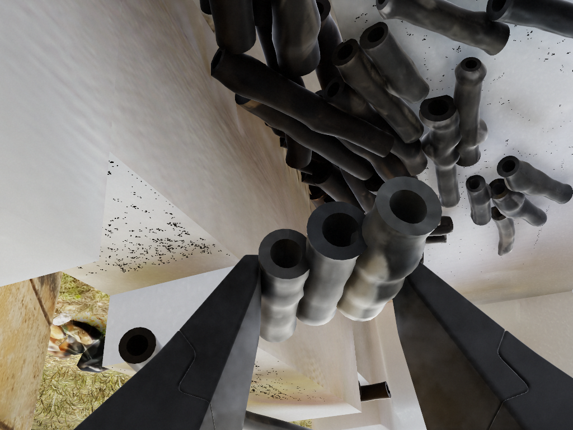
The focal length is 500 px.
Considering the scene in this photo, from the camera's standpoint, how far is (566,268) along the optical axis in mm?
421

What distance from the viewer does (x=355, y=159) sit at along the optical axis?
26.0 cm

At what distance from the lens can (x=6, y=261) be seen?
0.325 feet

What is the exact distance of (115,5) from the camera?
0.448 ft

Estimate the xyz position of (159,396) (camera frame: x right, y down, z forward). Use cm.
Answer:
(-1.9, 2.7, 7.4)

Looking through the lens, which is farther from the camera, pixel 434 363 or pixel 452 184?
pixel 452 184

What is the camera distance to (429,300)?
10.1 cm

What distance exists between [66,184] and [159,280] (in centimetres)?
9.8

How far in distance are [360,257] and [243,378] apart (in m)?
0.034

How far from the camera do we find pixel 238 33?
188mm

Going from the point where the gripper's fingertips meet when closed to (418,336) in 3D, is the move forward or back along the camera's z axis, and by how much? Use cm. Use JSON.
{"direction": "back", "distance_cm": 2.0}

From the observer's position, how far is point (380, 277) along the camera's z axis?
0.103 meters

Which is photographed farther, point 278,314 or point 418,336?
point 278,314

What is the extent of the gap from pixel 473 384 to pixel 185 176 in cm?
10.1

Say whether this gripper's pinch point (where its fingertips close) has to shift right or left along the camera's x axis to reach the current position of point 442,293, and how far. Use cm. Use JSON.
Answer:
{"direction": "right", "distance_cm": 2.1}

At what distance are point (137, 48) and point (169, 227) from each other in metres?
0.052

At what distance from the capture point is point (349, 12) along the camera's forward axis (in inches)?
7.57

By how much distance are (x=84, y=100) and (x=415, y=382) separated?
9.6 cm

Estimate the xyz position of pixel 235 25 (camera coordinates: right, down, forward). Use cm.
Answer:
(-1.9, -7.0, 18.4)

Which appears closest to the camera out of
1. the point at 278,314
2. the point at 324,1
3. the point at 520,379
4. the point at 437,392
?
the point at 520,379

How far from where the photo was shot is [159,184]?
135 mm

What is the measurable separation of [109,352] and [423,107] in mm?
172

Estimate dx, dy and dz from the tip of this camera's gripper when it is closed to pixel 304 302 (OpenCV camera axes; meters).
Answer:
(-0.007, 0.010, 0.004)

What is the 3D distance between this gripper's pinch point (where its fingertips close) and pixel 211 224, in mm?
52

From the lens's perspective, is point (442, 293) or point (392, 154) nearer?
point (442, 293)

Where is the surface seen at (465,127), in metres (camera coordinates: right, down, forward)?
(0.085, -0.041, 0.237)

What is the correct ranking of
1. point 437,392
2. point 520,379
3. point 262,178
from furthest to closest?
point 262,178 → point 437,392 → point 520,379
